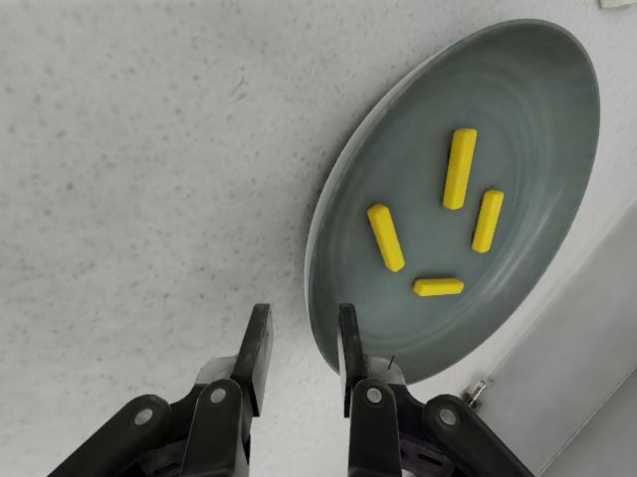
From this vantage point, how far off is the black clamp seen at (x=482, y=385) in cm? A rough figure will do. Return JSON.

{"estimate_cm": 36}

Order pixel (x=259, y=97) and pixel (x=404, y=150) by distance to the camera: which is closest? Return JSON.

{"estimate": "pixel (x=259, y=97)"}

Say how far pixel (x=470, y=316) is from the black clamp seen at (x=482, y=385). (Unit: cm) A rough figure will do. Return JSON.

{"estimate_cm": 15}

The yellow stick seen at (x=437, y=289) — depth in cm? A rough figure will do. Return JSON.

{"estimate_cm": 22}

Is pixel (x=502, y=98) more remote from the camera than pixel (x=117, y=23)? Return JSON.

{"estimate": true}

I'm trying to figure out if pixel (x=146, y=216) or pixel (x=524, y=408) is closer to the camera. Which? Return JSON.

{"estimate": "pixel (x=146, y=216)"}

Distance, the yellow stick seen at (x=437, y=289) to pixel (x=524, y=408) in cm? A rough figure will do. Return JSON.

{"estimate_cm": 30}

